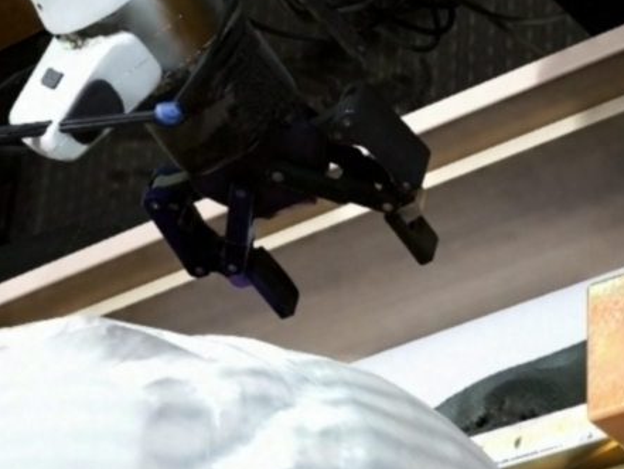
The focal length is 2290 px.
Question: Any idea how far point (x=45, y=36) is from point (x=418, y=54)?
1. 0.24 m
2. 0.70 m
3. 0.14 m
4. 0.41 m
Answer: 2

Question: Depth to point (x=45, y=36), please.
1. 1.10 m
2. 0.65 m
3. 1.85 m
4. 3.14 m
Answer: 4

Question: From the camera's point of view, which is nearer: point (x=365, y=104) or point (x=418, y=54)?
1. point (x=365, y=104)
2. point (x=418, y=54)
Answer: 1

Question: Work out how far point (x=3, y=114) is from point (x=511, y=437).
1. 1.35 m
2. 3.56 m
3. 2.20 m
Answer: 3

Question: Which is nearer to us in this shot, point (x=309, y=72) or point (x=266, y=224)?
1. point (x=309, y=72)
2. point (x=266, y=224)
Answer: 2

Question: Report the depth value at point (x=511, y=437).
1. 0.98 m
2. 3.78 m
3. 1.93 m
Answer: 1

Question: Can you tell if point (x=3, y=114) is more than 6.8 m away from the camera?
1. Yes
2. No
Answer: 2

